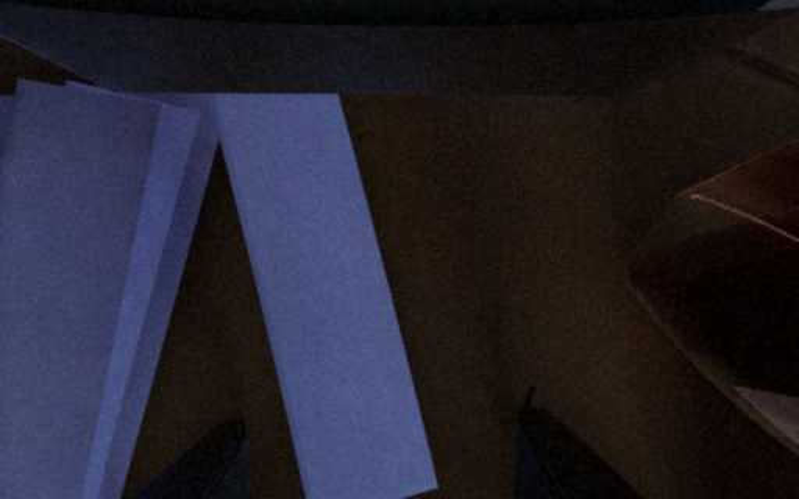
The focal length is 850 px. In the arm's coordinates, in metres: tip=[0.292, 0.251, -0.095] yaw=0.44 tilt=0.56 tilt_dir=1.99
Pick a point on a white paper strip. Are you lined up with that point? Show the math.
White paper strip: pixel (350, 320)
Going straight down, the gripper lands at: (383, 443)
Error right in the image: about -0.005 m
Error up in the image: about 0.018 m
Image right, in the arm's axes = (cos(yaw), sin(yaw)) = (cos(0.44), sin(0.44)) = (0.905, 0.426)
Image up, in the arm's axes = (-sin(yaw), cos(yaw)) = (-0.426, 0.905)
Move = error right * image right + error up * image up = -0.005 * (0.905, 0.426) + 0.018 * (-0.426, 0.905) = (-0.012, 0.014) m
New position = tip + move = (0.292, 0.251) + (-0.012, 0.014) = (0.280, 0.265) m
Distance to move = sqrt((-0.012)^2 + 0.014^2) = 0.018 m
Lined up (within 0.02 m)? 0.018 < 0.02, so yes
